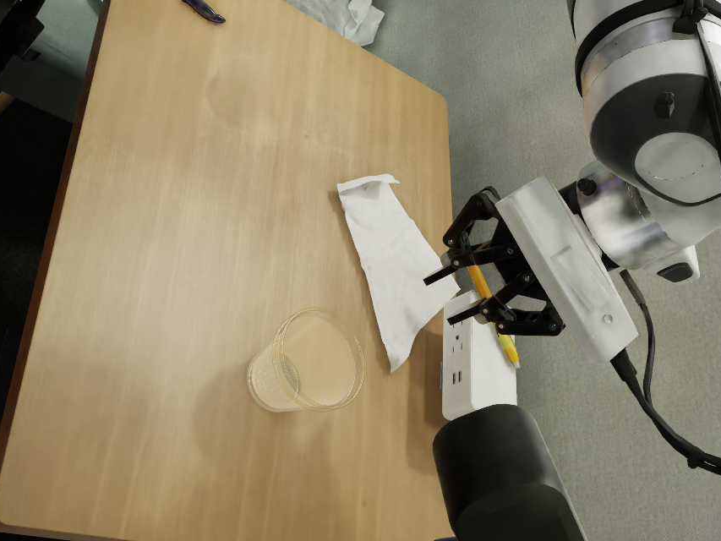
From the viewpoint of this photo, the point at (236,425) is 699 millimeters away.
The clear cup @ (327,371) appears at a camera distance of 733 millimeters.
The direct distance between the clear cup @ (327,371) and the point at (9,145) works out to 1029 millimeters.
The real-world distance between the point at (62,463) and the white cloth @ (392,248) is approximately 442 millimeters.
